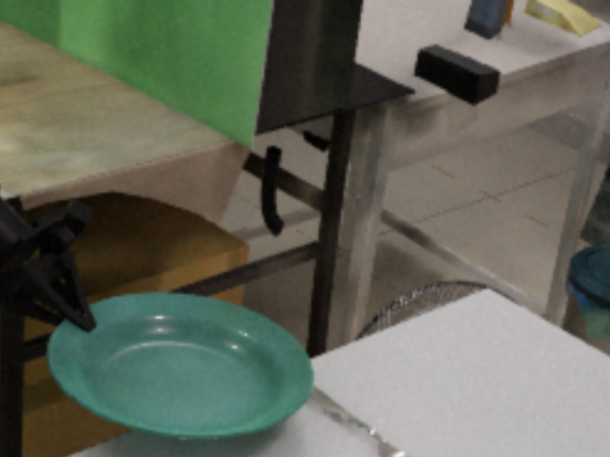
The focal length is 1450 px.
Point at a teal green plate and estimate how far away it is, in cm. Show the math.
Position in the image: (149, 339)
Endpoints: (47, 354), (313, 378)
Span in pixels = √((313 - 47)² + (378 - 354)²) = 267 px
Actual span ≈ 24.7 cm
Distance = focal length × actual span / span in pixels = 1450 × 24.7 / 267 = 134.1 cm
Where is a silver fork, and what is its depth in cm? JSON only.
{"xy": [396, 455], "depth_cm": 139.4}
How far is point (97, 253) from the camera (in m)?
2.289
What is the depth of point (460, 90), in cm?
230.4
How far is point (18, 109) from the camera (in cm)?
193.6
